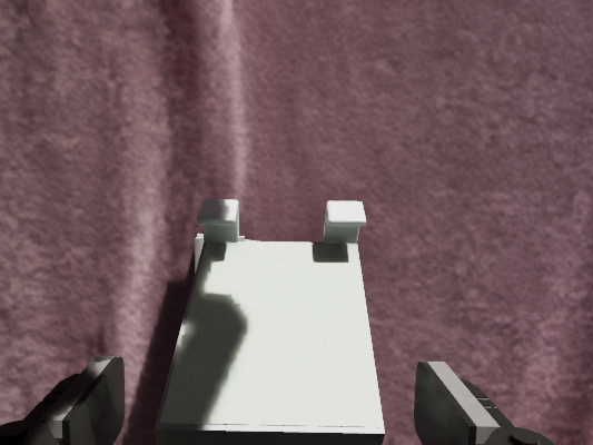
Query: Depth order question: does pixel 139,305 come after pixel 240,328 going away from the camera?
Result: yes
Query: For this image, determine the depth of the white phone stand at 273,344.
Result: 149mm
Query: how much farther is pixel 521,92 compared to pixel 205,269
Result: 28mm
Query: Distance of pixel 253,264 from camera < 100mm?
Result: no
